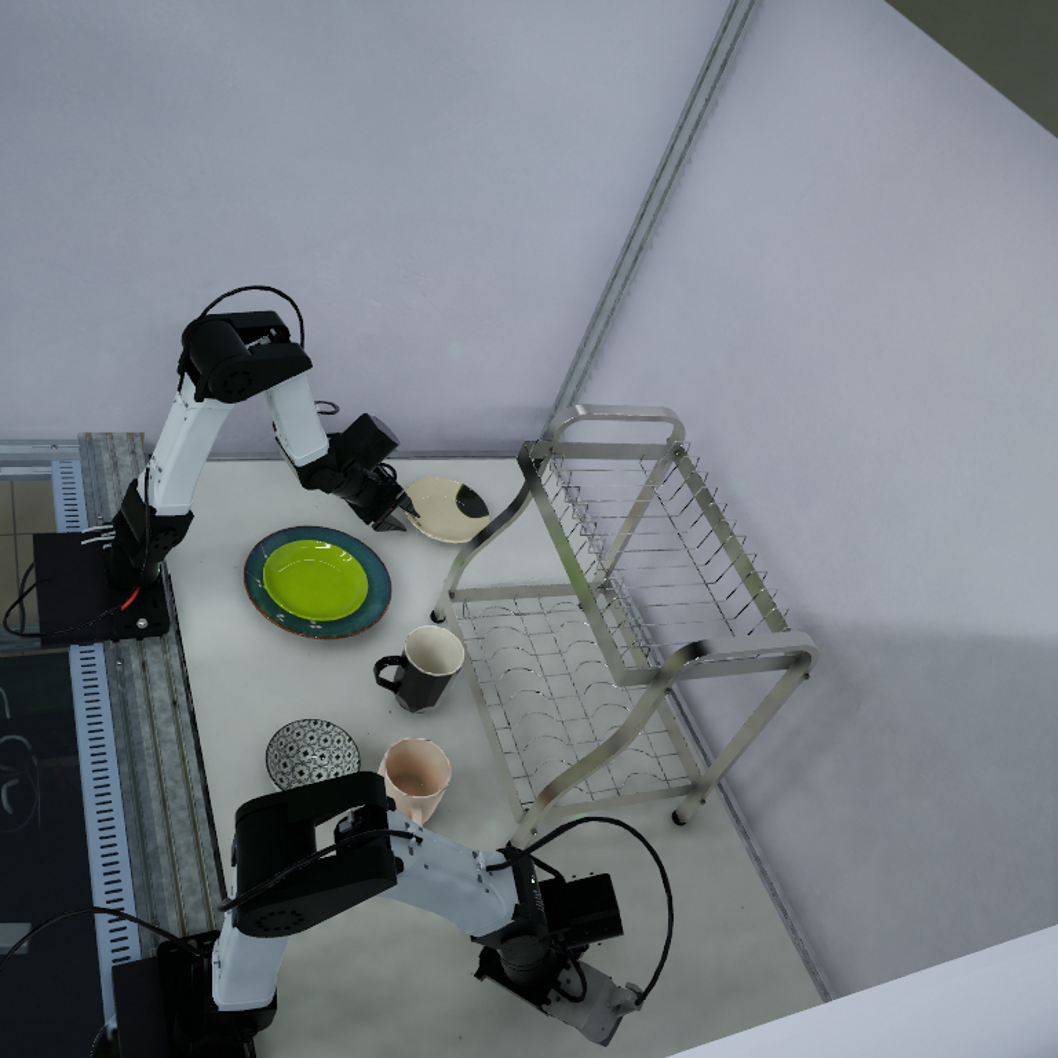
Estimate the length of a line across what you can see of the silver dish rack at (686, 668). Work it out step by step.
Real size ≈ 49.4 cm
Edge pixels: (513, 500), (698, 808)
Apparent size = √((698 − 513)² + (808 − 500)²) = 359 px
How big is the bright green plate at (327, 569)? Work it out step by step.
Real size ≈ 15.2 cm
Edge pixels: (263, 580), (367, 580)
Apparent size = 367 − 263 = 104 px
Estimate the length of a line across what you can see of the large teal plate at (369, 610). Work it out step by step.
Real size ≈ 21.4 cm
Edge pixels: (244, 582), (390, 582)
Apparent size = 390 − 244 = 146 px
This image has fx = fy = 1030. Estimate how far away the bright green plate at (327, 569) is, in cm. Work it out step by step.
Distance from the camera = focal length × real size / apparent size = 1030 × 15.2 / 104 = 150.5 cm
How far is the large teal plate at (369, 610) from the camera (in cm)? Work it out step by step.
Distance from the camera = focal length × real size / apparent size = 1030 × 21.4 / 146 = 151.0 cm
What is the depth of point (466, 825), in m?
1.34
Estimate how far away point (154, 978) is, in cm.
108.0
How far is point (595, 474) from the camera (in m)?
1.86
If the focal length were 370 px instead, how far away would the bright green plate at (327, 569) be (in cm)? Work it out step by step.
Distance from the camera = focal length × real size / apparent size = 370 × 15.2 / 104 = 54.1 cm
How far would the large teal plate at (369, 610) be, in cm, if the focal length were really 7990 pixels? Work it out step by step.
Distance from the camera = focal length × real size / apparent size = 7990 × 21.4 / 146 = 1171.1 cm
